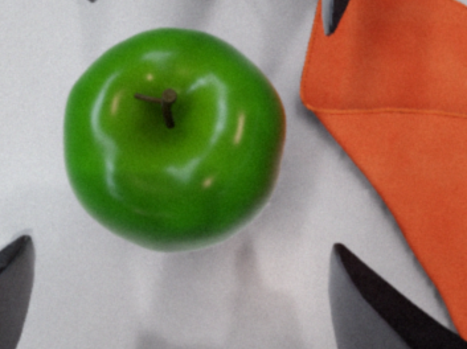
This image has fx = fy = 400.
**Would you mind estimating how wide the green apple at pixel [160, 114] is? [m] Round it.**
0.07 metres.

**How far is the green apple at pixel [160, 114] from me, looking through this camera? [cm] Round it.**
13 centimetres.

